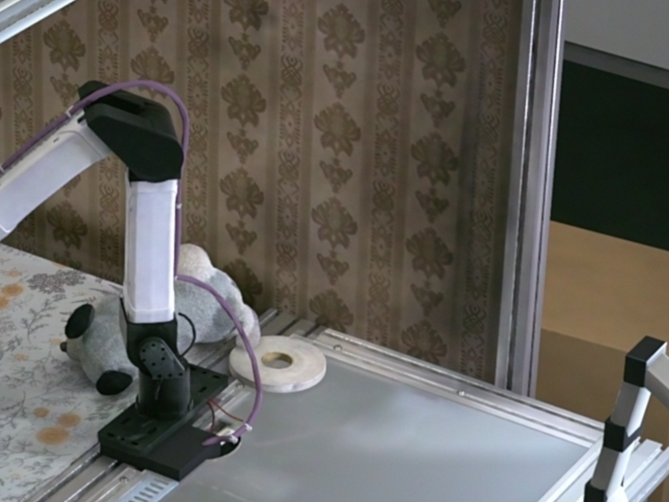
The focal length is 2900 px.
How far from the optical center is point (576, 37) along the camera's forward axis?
184.03 inches

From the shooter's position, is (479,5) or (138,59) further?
(138,59)

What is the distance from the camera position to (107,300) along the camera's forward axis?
3660 mm

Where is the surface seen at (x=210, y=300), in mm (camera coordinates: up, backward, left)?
(-63, -3691, 158)

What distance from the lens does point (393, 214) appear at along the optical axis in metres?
3.667

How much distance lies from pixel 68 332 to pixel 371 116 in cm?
46.3

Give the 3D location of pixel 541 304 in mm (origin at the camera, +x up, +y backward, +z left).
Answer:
(-67, -3642, -259)

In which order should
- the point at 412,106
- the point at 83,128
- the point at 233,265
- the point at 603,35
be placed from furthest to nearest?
the point at 603,35
the point at 233,265
the point at 412,106
the point at 83,128

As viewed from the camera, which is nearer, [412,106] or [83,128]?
[83,128]

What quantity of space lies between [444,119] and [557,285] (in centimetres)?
46.2

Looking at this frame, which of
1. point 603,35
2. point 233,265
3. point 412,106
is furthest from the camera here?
point 603,35

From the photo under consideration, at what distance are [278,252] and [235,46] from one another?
0.287 meters

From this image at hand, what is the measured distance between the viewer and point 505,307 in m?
3.630

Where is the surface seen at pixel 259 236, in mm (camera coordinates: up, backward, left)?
(19, -3800, 98)

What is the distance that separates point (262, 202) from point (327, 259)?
11.3 centimetres

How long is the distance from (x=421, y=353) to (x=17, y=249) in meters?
0.600

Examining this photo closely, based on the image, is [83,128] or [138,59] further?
[138,59]

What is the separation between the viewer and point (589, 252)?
158.27 inches

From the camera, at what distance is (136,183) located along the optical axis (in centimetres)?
337.5

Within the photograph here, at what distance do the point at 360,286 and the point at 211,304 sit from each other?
7.81 inches

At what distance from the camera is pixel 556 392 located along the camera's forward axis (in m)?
3.876

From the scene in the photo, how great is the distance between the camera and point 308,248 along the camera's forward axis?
12.347 ft

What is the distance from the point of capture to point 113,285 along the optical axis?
387.9 cm
